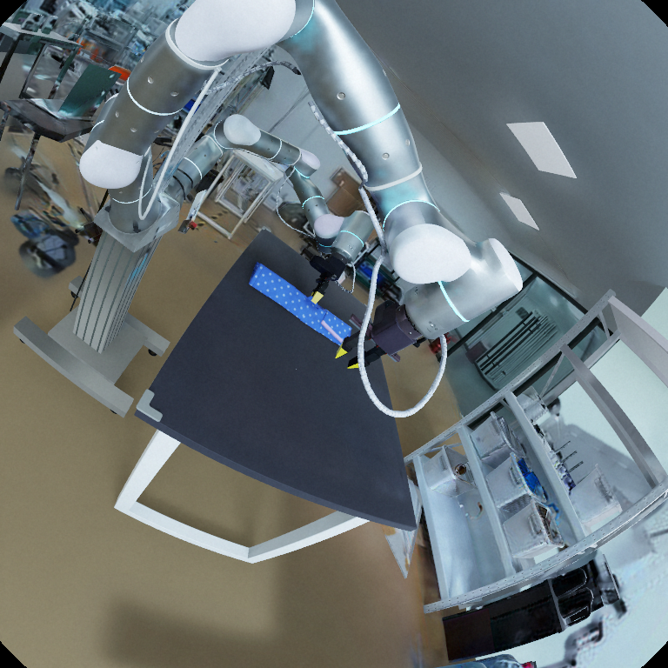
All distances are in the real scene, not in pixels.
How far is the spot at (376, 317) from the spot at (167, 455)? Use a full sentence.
Taking depth into account, the spot at (376, 317) and the spot at (167, 455) are 52.5 cm apart.
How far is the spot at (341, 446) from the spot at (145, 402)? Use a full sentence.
Taking depth into account, the spot at (341, 446) and the spot at (145, 402) are 45.0 cm apart.
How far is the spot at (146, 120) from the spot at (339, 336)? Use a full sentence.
Taking depth into account, the spot at (146, 120) and the spot at (339, 336) are 87.5 cm apart.
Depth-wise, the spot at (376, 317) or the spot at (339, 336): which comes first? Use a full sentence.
In the depth comparison of the spot at (376, 317) and the spot at (339, 336), the closer one is the spot at (376, 317).
